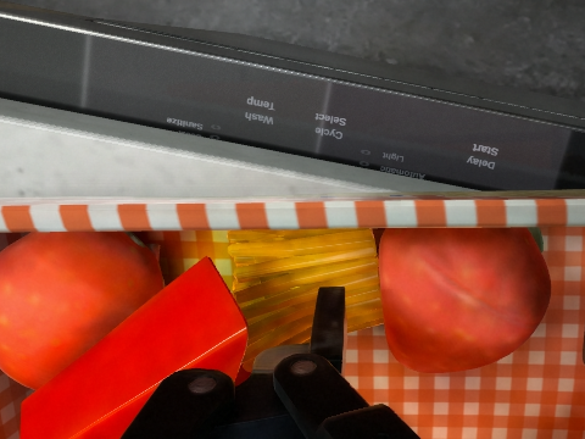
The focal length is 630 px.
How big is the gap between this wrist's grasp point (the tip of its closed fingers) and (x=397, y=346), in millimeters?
24

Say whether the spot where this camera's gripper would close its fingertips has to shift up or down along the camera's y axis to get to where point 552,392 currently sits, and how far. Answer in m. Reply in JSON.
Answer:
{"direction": "down", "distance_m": 0.036}

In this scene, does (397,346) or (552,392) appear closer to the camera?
(397,346)

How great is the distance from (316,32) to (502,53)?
31.0 cm

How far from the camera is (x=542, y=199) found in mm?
109

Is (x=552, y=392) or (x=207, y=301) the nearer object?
(x=207, y=301)

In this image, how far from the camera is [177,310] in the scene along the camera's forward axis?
0.167m

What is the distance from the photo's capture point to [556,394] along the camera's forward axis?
219 millimetres

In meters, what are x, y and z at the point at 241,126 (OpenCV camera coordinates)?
(-0.022, -0.040, 0.275)

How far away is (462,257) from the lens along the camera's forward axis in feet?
0.530

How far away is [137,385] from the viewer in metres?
0.158

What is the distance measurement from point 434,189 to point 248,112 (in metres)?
0.092

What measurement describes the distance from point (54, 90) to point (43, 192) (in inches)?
2.89

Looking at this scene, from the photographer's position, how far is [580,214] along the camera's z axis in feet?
0.354

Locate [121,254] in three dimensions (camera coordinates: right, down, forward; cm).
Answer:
(-5.0, 1.0, 18.8)

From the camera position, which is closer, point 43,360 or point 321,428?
point 321,428

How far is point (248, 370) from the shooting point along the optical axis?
0.679 feet

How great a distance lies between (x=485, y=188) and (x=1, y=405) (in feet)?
0.662

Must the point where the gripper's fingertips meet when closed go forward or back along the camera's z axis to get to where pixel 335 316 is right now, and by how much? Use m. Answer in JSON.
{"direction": "back", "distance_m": 0.023}

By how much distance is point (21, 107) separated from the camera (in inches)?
9.22

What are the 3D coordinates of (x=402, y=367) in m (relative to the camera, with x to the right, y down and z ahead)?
(0.039, 0.052, 0.221)

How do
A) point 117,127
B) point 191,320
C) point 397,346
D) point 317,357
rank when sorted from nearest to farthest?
point 317,357 < point 191,320 < point 397,346 < point 117,127

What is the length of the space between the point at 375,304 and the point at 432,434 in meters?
0.067

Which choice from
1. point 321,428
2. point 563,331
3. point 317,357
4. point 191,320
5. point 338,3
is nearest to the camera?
point 321,428

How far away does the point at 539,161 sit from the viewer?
10.51 inches

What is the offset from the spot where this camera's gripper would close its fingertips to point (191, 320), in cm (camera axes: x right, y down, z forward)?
(-7.1, 0.0, -0.6)

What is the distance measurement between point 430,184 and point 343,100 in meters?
0.060
